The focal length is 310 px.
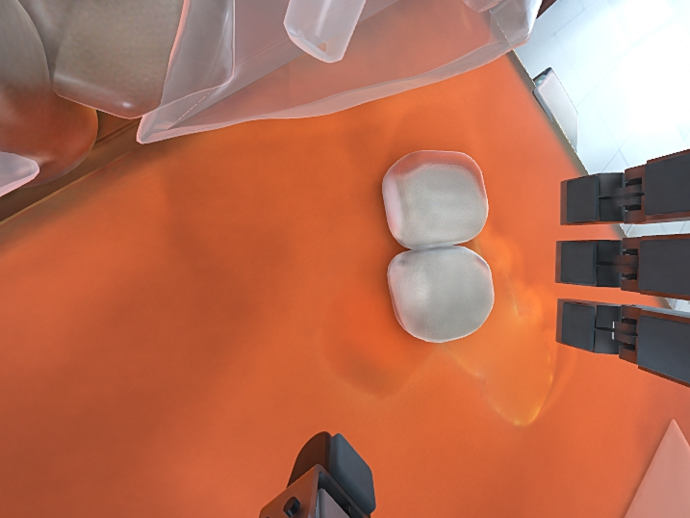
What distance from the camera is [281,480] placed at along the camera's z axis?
236 millimetres

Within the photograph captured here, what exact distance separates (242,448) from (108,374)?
0.097m

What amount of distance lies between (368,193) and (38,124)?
0.198m

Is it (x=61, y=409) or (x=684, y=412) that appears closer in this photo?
(x=61, y=409)

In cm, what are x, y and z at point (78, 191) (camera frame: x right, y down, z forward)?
(-16.0, -4.3, 22.2)

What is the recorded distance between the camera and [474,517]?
0.272m

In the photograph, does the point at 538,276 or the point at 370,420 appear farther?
the point at 538,276

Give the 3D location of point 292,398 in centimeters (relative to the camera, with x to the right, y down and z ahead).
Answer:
(-3.4, 10.4, 24.2)

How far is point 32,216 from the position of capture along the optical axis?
216mm

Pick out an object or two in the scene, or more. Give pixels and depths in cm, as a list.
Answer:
- plastic bag (402,18): 21.2 cm

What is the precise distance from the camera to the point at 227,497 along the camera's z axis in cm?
22.7

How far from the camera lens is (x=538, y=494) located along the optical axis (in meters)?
0.292

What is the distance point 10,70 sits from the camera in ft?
0.523

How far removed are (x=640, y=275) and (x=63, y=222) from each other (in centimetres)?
31.7

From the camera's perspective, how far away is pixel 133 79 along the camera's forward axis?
19.0 cm

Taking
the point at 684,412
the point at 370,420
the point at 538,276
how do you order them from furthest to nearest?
the point at 684,412
the point at 538,276
the point at 370,420

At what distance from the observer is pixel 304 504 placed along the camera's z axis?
0.268ft

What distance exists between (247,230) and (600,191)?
22.5 centimetres
